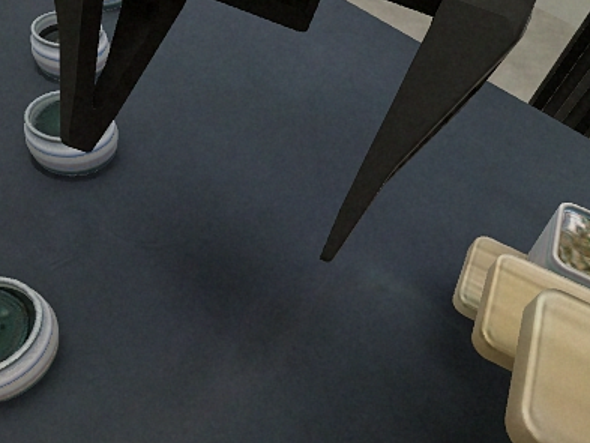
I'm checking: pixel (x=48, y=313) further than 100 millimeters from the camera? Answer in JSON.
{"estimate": true}
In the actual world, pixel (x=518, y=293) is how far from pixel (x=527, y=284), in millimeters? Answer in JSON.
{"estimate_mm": 8}
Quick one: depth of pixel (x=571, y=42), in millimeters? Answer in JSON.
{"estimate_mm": 668}
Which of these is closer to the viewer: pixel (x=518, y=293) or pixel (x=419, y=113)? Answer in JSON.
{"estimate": "pixel (x=419, y=113)"}
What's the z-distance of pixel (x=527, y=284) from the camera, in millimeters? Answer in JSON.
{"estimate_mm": 214}
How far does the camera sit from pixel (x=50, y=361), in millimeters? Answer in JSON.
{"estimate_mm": 253}
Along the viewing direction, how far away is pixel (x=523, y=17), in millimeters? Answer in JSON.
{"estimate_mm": 111}
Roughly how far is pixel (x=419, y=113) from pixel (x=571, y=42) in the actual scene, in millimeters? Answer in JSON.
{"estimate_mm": 683}
